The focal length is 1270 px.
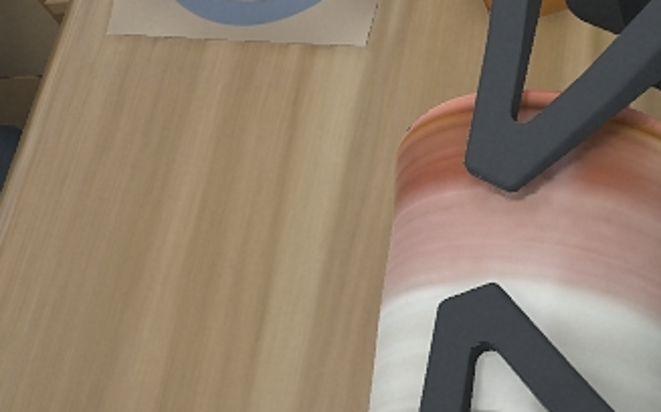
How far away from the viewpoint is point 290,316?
1.999 feet

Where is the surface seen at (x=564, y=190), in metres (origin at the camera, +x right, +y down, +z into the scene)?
(0.055, -0.003, 0.295)

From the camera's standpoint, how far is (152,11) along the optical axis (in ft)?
2.383

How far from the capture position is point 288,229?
632 mm

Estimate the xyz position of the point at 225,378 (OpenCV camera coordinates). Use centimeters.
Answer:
(-4.7, 7.9, 60.6)

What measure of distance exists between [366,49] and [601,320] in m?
0.397

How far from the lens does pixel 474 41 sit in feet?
2.115

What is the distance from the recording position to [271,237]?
633 mm

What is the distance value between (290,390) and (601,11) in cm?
29.1

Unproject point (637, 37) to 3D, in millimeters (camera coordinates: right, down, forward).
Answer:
(70, -38, 284)

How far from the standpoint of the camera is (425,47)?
2.144 feet

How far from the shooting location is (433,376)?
278 mm

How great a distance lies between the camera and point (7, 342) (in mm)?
658

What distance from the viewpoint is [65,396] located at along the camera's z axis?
0.632 m
